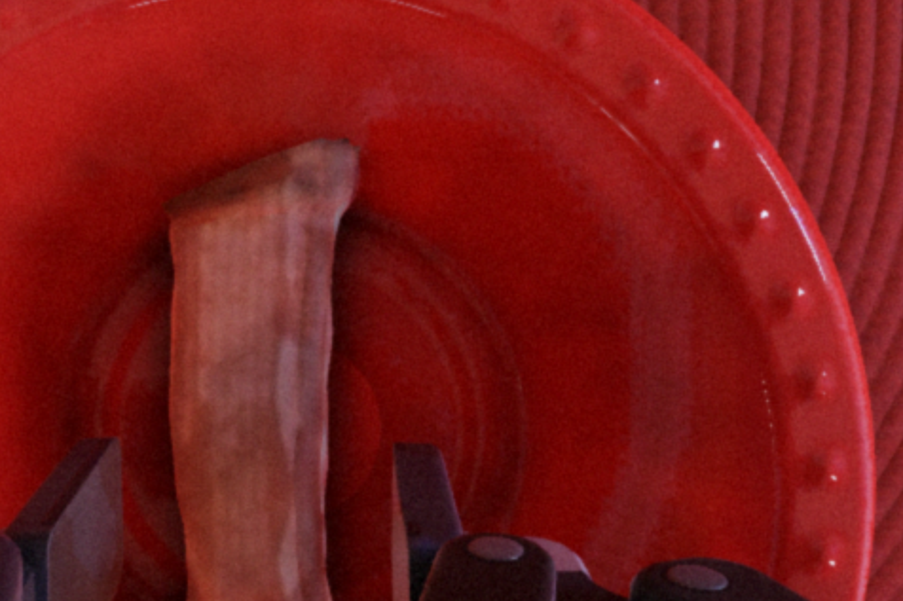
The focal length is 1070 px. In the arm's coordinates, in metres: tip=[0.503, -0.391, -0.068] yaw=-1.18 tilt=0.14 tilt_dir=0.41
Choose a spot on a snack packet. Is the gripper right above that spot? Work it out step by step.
Snack packet: at (238, 501)
Going straight down, the gripper lands at: (264, 485)
Offset right in the picture ≈ -0.004 m
Offset up in the picture ≈ -0.003 m
Picture right, in the arm's axes = (cos(yaw), sin(yaw)) = (cos(-1.18), sin(-1.18)) = (0.381, -0.925)
Picture up, in the arm's axes = (-sin(yaw), cos(yaw)) = (0.925, 0.381)
Move = offset right × picture right + offset up × picture up = -0.004 × (0.381, -0.925) + (-0.003) × (0.925, 0.381) = (-0.004, 0.003) m
Goal = tip + move = (0.503, -0.391) + (-0.004, 0.003) = (0.499, -0.388) m
Distance to move = √((-0.004)² + 0.003²) = 0.005 m
Lined up (within 0.02 m)? 0.005 < 0.02, so yes
